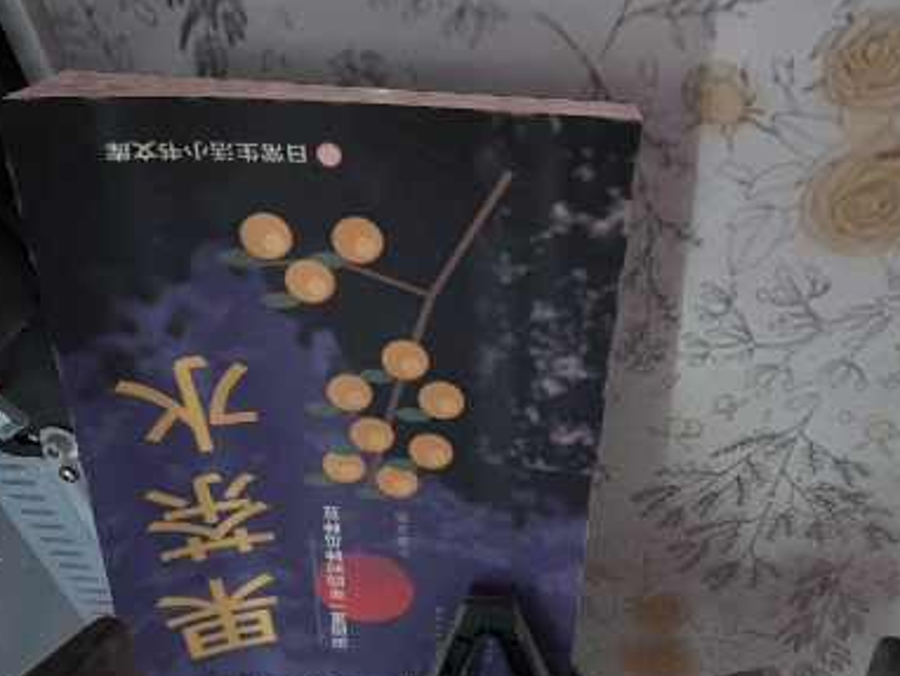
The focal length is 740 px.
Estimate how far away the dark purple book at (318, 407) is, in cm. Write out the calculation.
True size ≈ 14.2 cm
Edge pixels: (64, 392), (602, 424)
Size in pixels = √((602 - 64)² + (424 - 392)²) = 539 px
Distance from the camera = focal length × true size / size in pixels = 740 × 14.2 / 539 = 19.5 cm
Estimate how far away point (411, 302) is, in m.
0.188
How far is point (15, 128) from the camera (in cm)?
16.3
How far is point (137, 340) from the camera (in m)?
0.192
